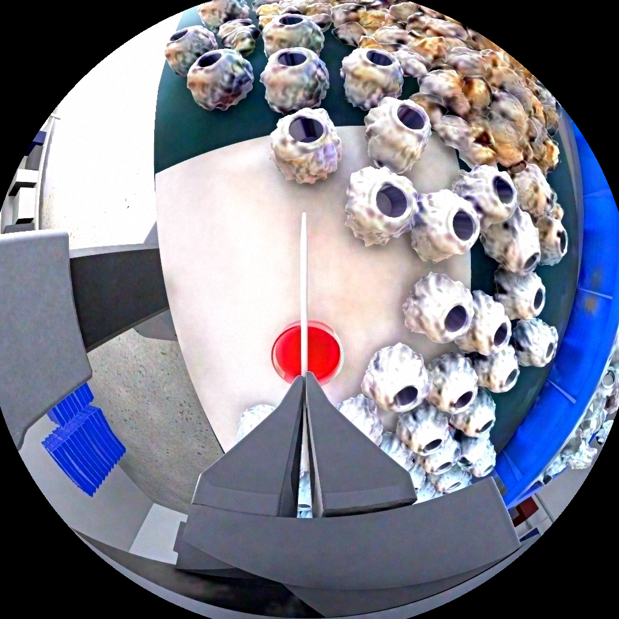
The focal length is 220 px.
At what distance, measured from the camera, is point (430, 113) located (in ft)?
0.267

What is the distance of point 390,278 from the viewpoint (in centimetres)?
12.9

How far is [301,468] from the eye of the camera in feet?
0.457

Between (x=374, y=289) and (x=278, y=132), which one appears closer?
(x=278, y=132)

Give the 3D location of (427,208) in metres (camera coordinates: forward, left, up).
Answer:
(0.091, -0.057, 0.049)

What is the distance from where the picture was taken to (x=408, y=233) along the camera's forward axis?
0.121 m

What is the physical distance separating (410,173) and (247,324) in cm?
14.2

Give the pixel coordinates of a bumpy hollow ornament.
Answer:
(447, 389)

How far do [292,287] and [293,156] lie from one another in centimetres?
7.4

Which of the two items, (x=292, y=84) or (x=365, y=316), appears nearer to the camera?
(x=292, y=84)

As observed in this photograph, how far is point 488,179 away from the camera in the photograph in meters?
0.076

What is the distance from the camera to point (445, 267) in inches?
4.94

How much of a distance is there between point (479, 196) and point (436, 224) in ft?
0.121

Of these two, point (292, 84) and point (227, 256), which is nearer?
point (292, 84)

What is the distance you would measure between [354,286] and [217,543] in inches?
5.13

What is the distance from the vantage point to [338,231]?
4.83 inches

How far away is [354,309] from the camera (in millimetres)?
135

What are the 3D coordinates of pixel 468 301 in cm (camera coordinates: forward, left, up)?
(9.0, -7.8, 0.4)
